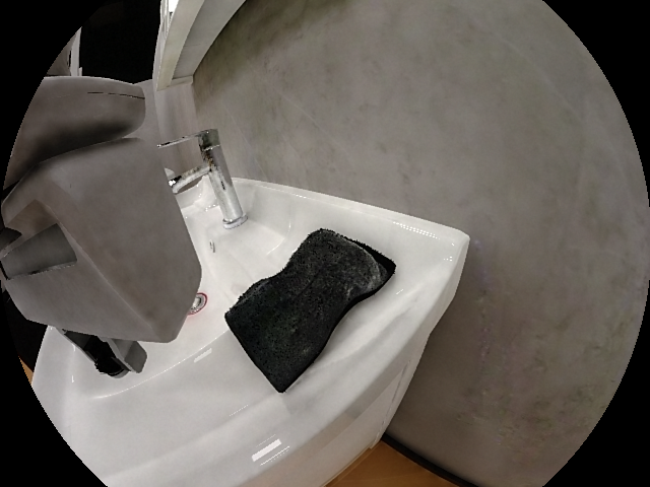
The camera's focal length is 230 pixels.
- So how far away from us is the tap near (205,138) in this picture? Answer in a sentence.
- The depth of the tap near (205,138) is 325 millimeters.
- From the camera, how far is point (248,112)? Answer in a sentence.
- The depth of point (248,112) is 374 millimeters.
- How far off is point (474,171) from whoever took this picture? Answer in a sentence.
- Along the camera's viewing axis, point (474,171) is 154 millimeters out.
- camera to point (114,218) distance pls
Answer in a sentence.
- The camera is separated from point (114,218) by 41 millimeters.
